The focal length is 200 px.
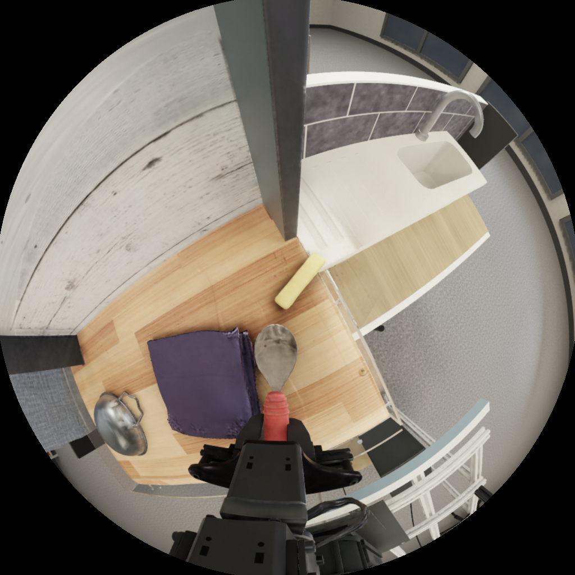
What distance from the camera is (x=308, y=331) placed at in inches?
6.73

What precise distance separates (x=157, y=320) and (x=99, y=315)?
10.8cm

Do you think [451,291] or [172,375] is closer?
[172,375]

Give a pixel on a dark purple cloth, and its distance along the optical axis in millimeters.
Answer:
[208, 401], 158 millimeters

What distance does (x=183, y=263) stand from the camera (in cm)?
18.2

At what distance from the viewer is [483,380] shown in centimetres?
68.4

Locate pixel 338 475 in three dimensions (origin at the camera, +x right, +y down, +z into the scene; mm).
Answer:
(28, 103, 74)

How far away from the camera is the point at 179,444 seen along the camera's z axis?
15.6cm

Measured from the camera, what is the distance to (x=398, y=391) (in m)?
0.71

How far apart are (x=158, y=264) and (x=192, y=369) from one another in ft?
0.37

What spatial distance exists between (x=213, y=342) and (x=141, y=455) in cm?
22.1

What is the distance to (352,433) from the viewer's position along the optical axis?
156 millimetres

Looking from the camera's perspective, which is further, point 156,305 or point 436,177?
point 436,177

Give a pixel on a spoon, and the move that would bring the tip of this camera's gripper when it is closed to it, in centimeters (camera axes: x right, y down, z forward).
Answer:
[275, 337], offset (0.0, -8.0, 0.5)

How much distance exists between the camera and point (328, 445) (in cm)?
15.5

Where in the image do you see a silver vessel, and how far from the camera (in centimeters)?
(124, 442), 13.0 centimeters

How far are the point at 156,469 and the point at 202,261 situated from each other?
0.28m

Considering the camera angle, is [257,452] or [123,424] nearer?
[257,452]

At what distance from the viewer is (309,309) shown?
0.569ft

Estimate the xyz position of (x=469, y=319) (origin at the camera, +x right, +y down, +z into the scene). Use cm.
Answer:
(95.2, 16.6, 73.9)
